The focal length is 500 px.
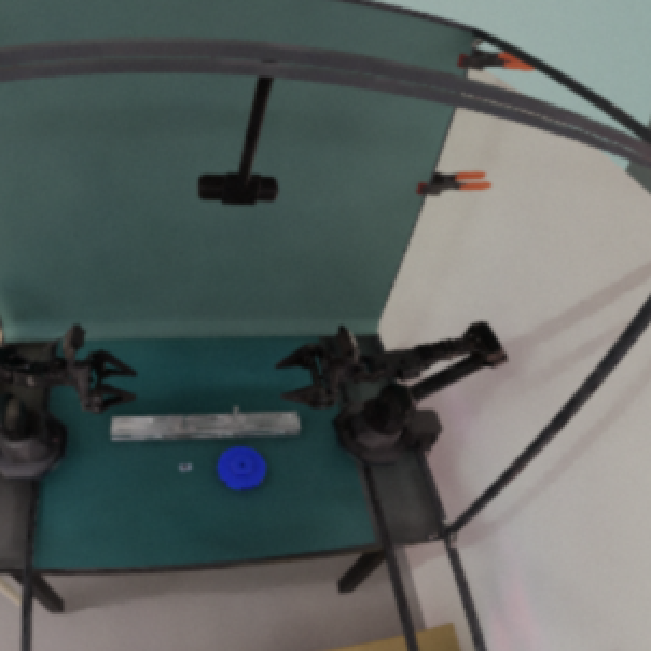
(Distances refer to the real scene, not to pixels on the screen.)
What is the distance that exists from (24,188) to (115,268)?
0.337m

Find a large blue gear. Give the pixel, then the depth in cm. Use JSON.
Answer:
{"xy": [242, 462], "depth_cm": 118.7}

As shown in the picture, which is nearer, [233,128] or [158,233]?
[233,128]

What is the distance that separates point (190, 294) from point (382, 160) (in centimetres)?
64.7

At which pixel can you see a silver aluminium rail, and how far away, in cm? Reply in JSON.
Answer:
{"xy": [167, 430], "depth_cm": 120.7}

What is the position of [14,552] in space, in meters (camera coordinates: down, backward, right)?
(0.512, -0.880, -0.701)

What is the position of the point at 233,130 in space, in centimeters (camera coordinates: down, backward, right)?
(-45.3, -107.1, -19.9)

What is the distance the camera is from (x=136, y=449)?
1165 mm

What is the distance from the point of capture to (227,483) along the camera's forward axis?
1.147 m

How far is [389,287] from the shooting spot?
1548 mm

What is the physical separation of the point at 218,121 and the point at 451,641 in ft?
5.646

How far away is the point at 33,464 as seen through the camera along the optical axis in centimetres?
100.5

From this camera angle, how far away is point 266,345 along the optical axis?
1531mm

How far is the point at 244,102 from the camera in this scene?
1.029 meters

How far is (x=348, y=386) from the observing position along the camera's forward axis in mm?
1486

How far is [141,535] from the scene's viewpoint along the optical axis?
100.5 centimetres

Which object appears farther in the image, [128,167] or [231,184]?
[128,167]

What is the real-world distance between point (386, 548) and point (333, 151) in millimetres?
973

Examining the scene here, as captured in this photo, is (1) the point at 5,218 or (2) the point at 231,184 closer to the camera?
(2) the point at 231,184
